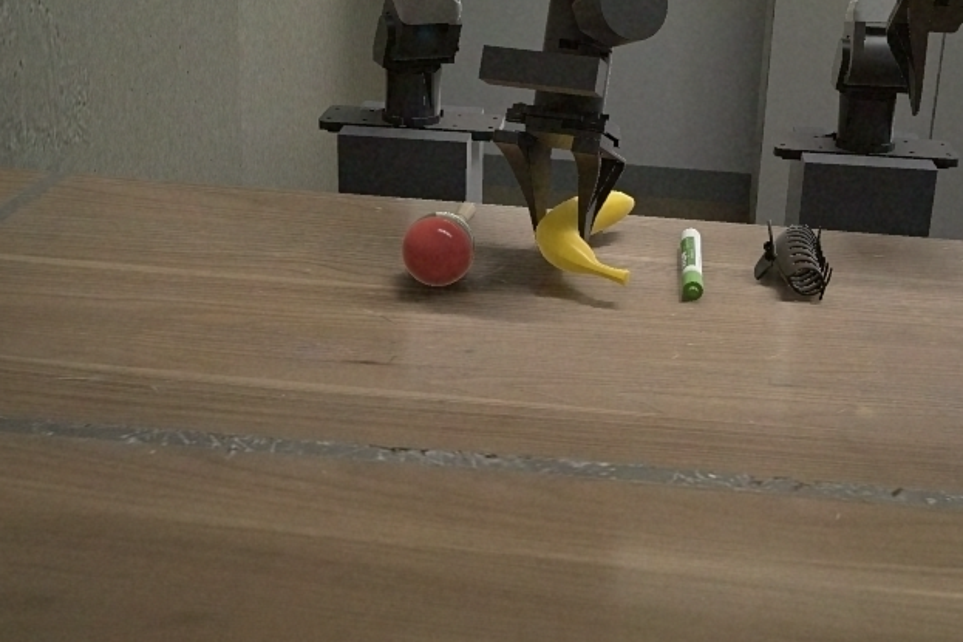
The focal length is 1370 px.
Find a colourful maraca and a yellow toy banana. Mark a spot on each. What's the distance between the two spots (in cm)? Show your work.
Colourful maraca: at (438, 248), depth ≈ 105.3 cm
Yellow toy banana: at (555, 243), depth ≈ 108.6 cm
Difference across the image ≈ 8.9 cm
Depth difference = 108.6 - 105.3 = 3.3 cm
Total distance = √(difference across the image² + depth difference²) = √(8.9² + 3.3²) = 9.5 cm
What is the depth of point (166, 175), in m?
2.160
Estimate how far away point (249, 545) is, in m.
0.743
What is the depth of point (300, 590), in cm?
70.7
